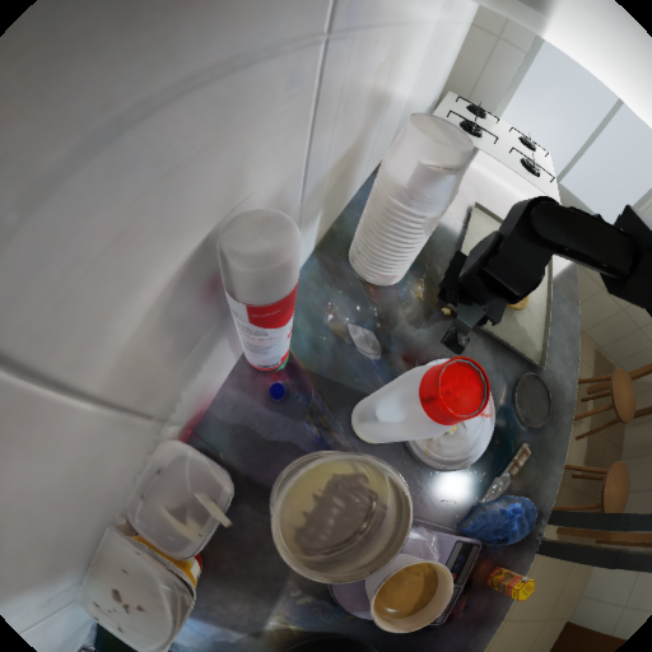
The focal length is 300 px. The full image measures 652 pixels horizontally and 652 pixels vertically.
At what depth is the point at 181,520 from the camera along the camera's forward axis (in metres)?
0.23

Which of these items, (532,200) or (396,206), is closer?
(532,200)

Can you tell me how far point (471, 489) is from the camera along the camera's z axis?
376mm

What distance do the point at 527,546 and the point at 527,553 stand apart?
0.045 feet

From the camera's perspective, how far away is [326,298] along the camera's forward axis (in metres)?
0.46

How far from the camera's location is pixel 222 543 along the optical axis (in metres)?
0.30

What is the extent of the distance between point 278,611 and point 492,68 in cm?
179.5

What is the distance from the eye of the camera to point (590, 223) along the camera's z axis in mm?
219

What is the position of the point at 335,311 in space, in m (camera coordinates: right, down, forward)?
(0.015, -0.022, 0.457)

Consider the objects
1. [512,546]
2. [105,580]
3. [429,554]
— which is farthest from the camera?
[512,546]

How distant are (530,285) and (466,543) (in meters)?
0.36

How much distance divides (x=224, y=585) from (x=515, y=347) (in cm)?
61.0

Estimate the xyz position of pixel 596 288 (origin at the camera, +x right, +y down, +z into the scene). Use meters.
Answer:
(1.758, -0.244, 1.380)

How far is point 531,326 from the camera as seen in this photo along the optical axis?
508 millimetres

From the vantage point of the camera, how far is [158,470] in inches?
9.86

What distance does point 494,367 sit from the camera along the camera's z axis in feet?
1.52

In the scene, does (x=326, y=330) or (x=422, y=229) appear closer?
(x=422, y=229)
